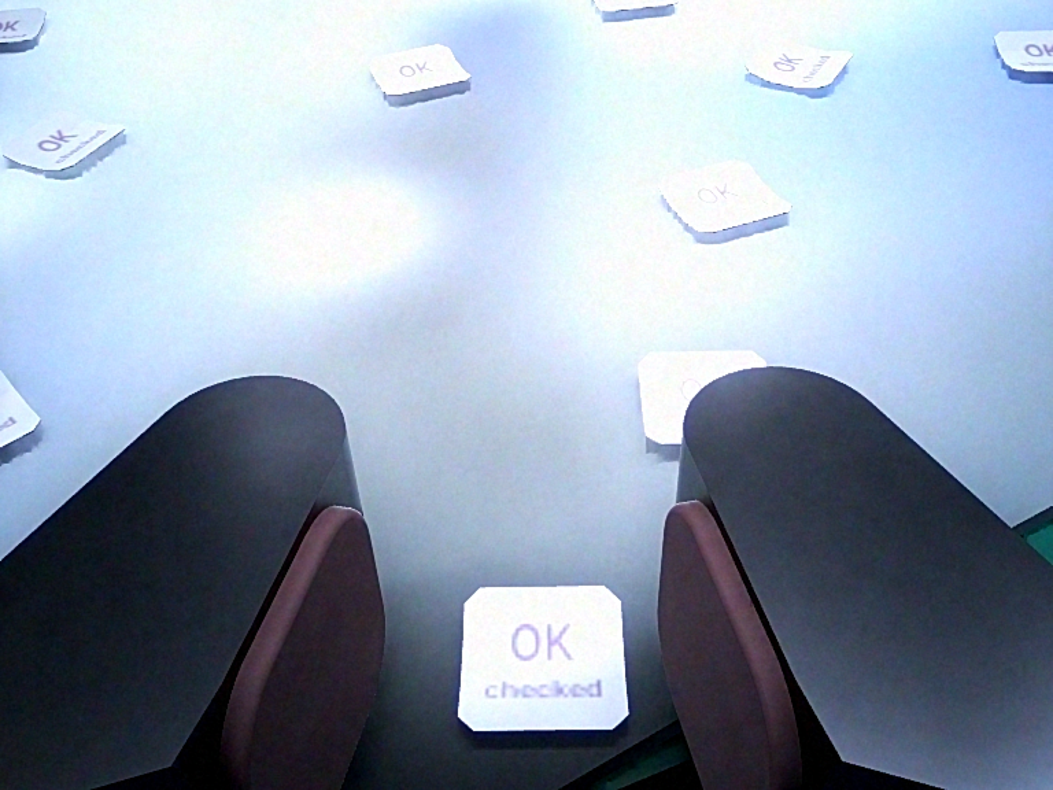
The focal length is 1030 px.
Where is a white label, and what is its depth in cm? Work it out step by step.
Pixel: (560, 652)
Edges: (462, 660), (623, 658)
Size in pixels = √((623 - 462)² + (660 - 658)²) = 161 px
True size ≈ 2.1 cm
Distance = focal length × true size / size in pixels = 1030 × 2.1 / 161 = 13.4 cm
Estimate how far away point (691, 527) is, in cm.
9.8
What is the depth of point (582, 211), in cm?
20.6
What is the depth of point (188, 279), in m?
0.195
